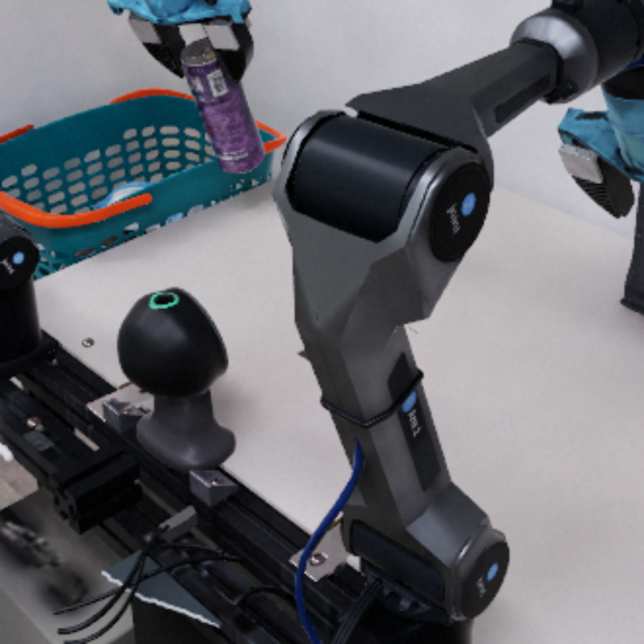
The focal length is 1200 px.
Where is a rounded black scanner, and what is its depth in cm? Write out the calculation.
Location: (184, 336)
Edge pixels: (157, 291), (200, 469)
Size in pixels = sqrt((200 - 157)^2 + (469 - 291)^2) = 183 px
Actual size ≈ 16.4 cm
Distance from the camera = focal length * actual size / size in pixels = 1200 * 16.4 / 183 = 107.5 cm
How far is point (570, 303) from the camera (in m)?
1.271
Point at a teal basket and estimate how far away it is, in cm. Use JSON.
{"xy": [22, 147], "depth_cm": 157.3}
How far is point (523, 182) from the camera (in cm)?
148.4
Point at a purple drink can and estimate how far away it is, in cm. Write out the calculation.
Location: (229, 100)
Edge pixels: (198, 39), (248, 171)
Size in pixels = sqrt((248 - 198)^2 + (171 - 39)^2) = 141 px
Actual size ≈ 16.1 cm
Distance from the camera = focal length * actual size / size in pixels = 1200 * 16.1 / 141 = 137.0 cm
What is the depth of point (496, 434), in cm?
108.3
